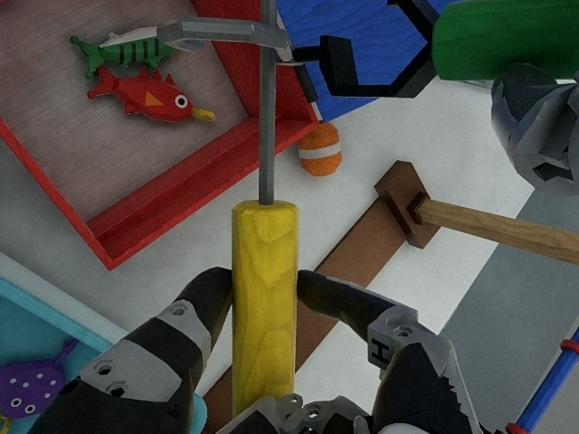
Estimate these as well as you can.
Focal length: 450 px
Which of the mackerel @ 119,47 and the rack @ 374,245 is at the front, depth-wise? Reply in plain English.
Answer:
The nearer to the camera, of the mackerel @ 119,47 and the rack @ 374,245, is the mackerel.
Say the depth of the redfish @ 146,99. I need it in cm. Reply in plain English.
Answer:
The camera is separated from the redfish @ 146,99 by 27.4 centimeters.
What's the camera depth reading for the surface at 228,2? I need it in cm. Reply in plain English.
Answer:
The surface at 228,2 is at a depth of 25.3 centimeters.
